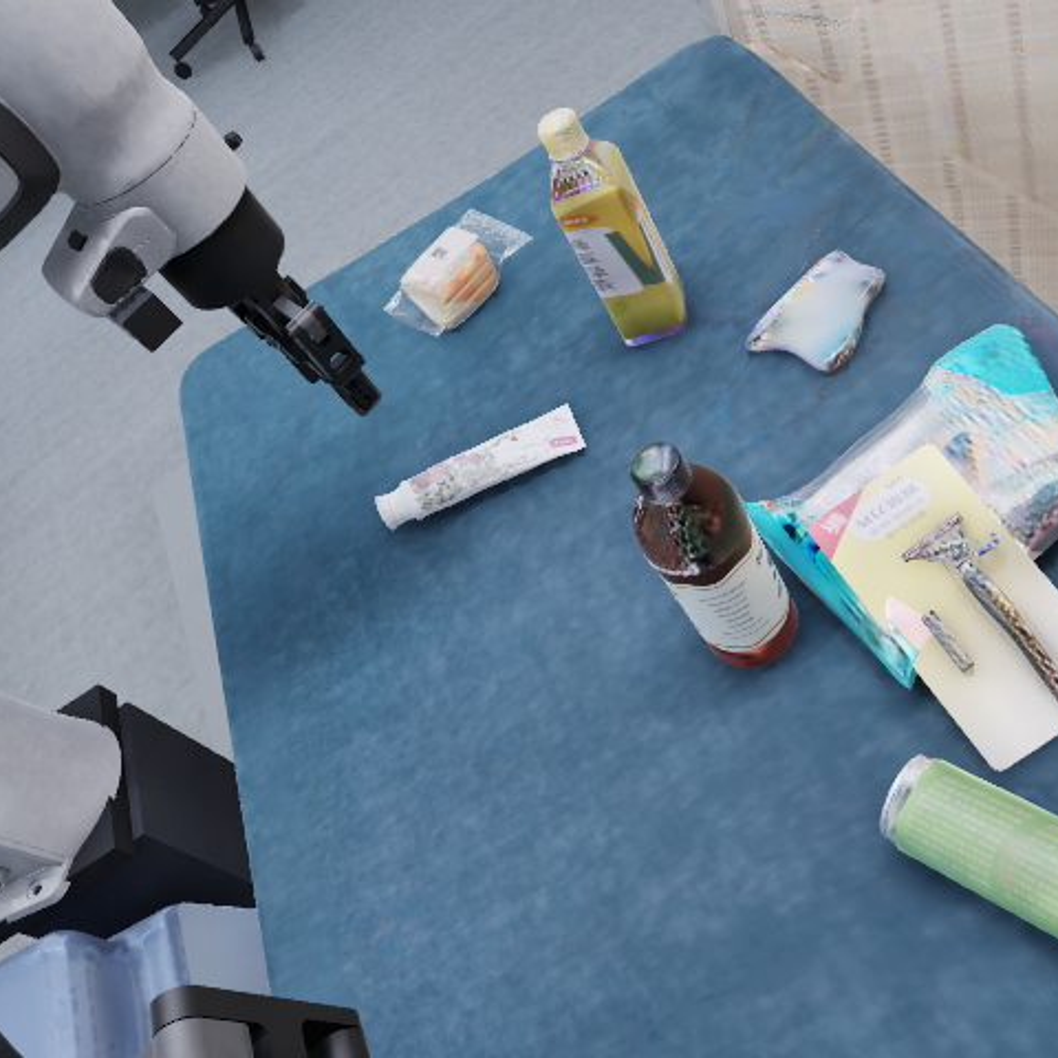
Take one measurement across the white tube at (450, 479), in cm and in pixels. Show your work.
Actual size ≈ 17.8 cm
Edges: (379, 511), (575, 425)
Apparent size = sqrt((575 - 379)^2 + (511 - 425)^2) = 214 px
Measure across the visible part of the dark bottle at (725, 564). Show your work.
Actual size ≈ 6.2 cm
Edges: (672, 594), (762, 544)
Apparent size = sqrt((762 - 672)^2 + (594 - 544)^2) = 103 px
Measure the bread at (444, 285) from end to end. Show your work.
Actual size ≈ 13.8 cm
Edges: (410, 325), (500, 222)
Apparent size = sqrt((500 - 410)^2 + (325 - 222)^2) = 137 px
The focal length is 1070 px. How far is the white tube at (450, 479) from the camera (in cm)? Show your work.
Depth = focal length * actual size / apparent size = 1070 * 17.8 / 214 = 89.0 cm
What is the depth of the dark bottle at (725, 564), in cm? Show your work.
Depth = focal length * actual size / apparent size = 1070 * 6.2 / 103 = 64.4 cm
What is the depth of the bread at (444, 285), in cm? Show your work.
Depth = focal length * actual size / apparent size = 1070 * 13.8 / 137 = 107.8 cm
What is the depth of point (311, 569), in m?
0.934
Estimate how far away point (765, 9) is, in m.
1.163
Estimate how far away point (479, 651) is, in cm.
80.9
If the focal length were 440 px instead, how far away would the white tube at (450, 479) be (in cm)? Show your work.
Depth = focal length * actual size / apparent size = 440 * 17.8 / 214 = 36.6 cm
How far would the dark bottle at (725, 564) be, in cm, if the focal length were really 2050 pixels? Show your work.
Depth = focal length * actual size / apparent size = 2050 * 6.2 / 103 = 123.4 cm
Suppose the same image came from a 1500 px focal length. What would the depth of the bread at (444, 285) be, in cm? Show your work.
Depth = focal length * actual size / apparent size = 1500 * 13.8 / 137 = 151.1 cm
